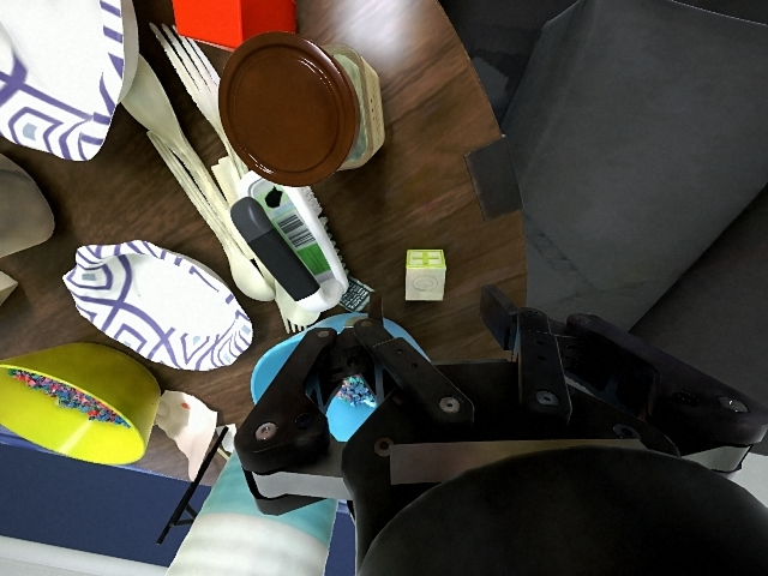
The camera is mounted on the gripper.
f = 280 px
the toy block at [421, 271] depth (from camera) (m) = 0.203
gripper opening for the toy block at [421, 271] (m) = 0.029
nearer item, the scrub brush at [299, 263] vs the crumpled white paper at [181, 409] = scrub brush
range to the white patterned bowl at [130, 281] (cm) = 26.4
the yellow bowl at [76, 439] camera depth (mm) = 351
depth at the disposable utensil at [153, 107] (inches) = 6.9
